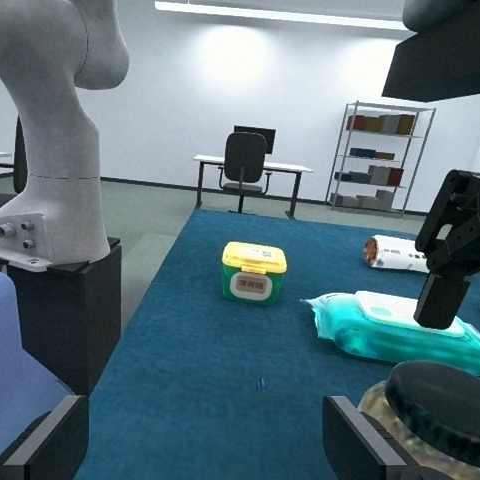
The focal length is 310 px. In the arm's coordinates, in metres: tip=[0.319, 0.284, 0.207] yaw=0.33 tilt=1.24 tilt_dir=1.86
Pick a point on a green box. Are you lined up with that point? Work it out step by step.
Green box: pixel (249, 272)
Going straight down, the gripper lands: below the image
Gap right in the image ~ 0.067 m
Gap up in the image ~ 0.297 m
Image right, in the arm's axes = (cos(yaw), sin(yaw)) = (cos(0.33), sin(0.33)) = (0.946, 0.324)
Image up, in the arm's axes = (-sin(yaw), cos(yaw)) = (-0.324, 0.946)
Move = gap right * image right + gap up * image up = 0.067 * (0.946, 0.324) + 0.297 * (-0.324, 0.946) = (-0.033, 0.303) m
Target = tip + move = (0.319, 0.284) + (-0.033, 0.303) = (0.286, 0.587) m
Length of the move = sqrt((-0.033)**2 + 0.303**2) = 0.305 m
Lined up (within 0.02 m)? 0.305 >= 0.02, so no
